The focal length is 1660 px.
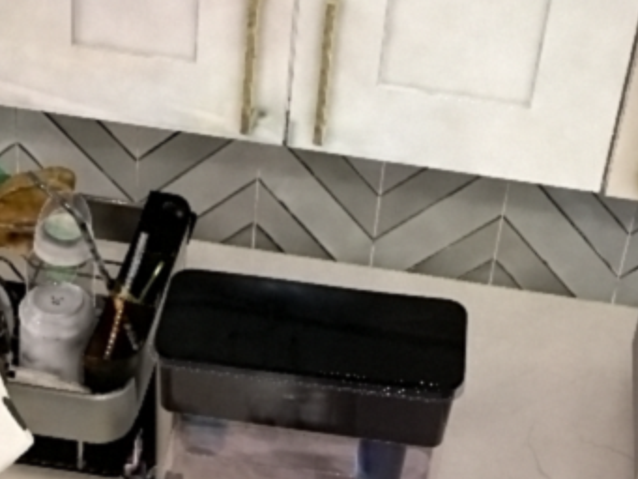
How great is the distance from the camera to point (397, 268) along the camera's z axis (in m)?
2.05

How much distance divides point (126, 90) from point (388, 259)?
0.57 m

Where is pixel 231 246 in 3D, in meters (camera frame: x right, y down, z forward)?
(-0.110, 0.008, 2.067)

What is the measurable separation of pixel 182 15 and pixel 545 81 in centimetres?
33.5

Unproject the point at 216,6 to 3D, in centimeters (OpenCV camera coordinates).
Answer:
(-9.3, -21.0, 150.4)

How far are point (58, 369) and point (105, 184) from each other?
380 millimetres

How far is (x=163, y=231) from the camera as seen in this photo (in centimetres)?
184.8

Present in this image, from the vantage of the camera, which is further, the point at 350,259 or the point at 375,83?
the point at 350,259

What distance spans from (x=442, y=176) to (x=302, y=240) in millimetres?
201

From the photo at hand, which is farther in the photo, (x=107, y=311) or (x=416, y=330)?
(x=107, y=311)

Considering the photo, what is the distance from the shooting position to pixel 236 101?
1.56m

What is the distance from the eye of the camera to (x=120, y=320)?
5.585 ft

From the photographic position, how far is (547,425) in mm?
1850

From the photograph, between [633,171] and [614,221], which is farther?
[614,221]

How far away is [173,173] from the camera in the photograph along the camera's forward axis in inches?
79.33

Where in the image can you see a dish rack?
(94, 414)

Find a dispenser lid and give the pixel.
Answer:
(429, 354)

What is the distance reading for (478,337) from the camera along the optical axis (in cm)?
196.4

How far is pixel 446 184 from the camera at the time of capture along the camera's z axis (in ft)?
6.46
